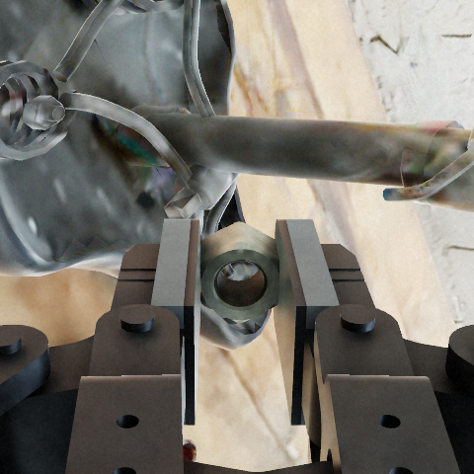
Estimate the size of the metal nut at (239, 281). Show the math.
Physical size: about 1.9 cm
Edge pixels: (239, 221), (239, 322)
Size in the image = 322 - 221 = 101 px
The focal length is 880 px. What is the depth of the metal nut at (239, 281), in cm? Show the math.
Depth = focal length * physical size / size in the image = 880 * 1.9 / 101 = 16.6 cm
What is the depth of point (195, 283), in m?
0.14
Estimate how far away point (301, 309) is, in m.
0.13
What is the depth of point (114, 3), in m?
0.34
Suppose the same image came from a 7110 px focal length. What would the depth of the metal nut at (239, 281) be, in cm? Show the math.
Depth = focal length * physical size / size in the image = 7110 * 1.9 / 101 = 133.8 cm
